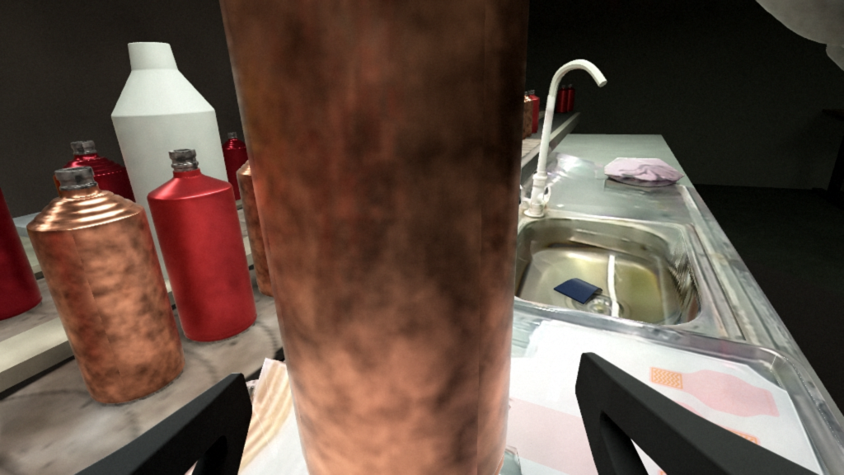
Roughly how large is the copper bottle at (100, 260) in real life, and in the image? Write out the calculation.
Physical size ≈ 20.4 cm
Edge pixels: (66, 168), (151, 394)
Apparent size = √((151 - 66)² + (394 - 168)²) = 241 px
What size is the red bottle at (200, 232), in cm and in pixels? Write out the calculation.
Physical size ≈ 20.4 cm
Edge pixels: (178, 149), (228, 338)
Apparent size = √((228 - 178)² + (338 - 149)²) = 196 px
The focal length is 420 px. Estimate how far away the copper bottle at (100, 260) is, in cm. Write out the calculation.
Depth = focal length × physical size / apparent size = 420 × 20.4 / 241 = 35.6 cm
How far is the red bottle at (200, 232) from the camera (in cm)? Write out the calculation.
Depth = focal length × physical size / apparent size = 420 × 20.4 / 196 = 43.7 cm
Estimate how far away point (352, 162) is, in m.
0.091
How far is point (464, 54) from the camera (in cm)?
8.8
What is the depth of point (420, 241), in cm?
9.9
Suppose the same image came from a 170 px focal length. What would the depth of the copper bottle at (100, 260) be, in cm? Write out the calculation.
Depth = focal length × physical size / apparent size = 170 × 20.4 / 241 = 14.4 cm
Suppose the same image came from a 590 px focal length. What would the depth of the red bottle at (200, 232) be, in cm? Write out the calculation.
Depth = focal length × physical size / apparent size = 590 × 20.4 / 196 = 61.4 cm
